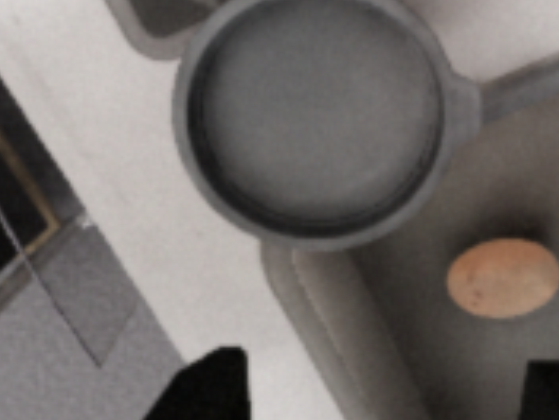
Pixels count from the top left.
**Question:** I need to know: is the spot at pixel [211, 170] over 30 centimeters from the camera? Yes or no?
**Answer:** No

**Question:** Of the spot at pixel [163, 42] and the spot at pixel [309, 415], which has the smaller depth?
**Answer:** The spot at pixel [163, 42]

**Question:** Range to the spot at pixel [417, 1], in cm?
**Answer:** 15.6 centimeters

